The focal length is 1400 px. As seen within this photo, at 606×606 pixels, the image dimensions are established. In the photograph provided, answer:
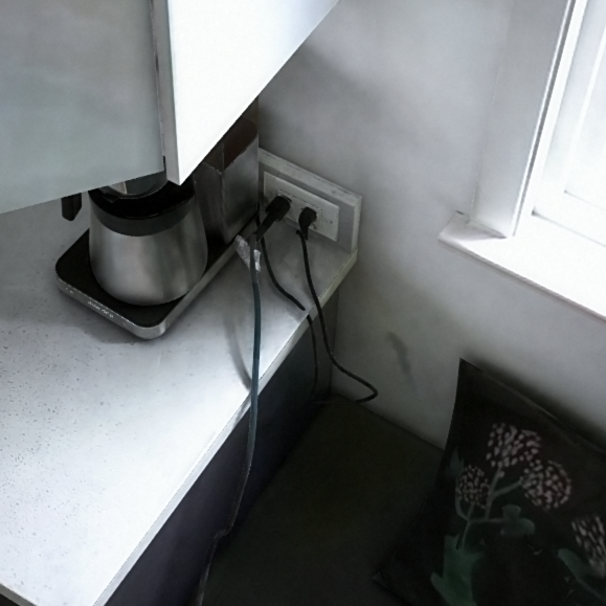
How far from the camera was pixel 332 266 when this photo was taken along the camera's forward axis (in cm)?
191.1

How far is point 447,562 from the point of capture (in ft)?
6.472

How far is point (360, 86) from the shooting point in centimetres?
168.9

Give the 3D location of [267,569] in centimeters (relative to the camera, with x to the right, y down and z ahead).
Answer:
(-5.2, 39.2, 206.8)

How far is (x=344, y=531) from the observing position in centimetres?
210.9

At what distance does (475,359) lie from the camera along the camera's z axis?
198.3cm

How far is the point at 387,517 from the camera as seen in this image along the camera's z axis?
83.64 inches

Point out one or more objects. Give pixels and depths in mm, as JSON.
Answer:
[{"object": "steel coffee carafe", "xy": [127, 249], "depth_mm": 1729}]

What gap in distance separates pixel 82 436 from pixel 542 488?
0.616 m

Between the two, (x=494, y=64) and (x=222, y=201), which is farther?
(x=222, y=201)

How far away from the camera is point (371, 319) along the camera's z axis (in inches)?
80.88

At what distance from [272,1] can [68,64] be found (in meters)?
0.241

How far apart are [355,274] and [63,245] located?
0.411 metres

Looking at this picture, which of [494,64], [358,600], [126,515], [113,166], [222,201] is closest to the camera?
[113,166]

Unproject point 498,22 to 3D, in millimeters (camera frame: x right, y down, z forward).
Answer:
(210, -300, 1492)

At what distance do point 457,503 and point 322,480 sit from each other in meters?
0.274

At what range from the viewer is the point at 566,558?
1.874 metres

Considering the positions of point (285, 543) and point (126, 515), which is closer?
point (126, 515)
